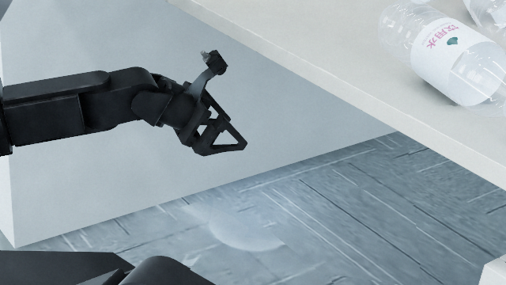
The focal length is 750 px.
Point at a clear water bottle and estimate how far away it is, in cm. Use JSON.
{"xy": [447, 45], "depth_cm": 63.2}
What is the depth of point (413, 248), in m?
1.762
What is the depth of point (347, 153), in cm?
215.2
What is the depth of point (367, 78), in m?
0.681
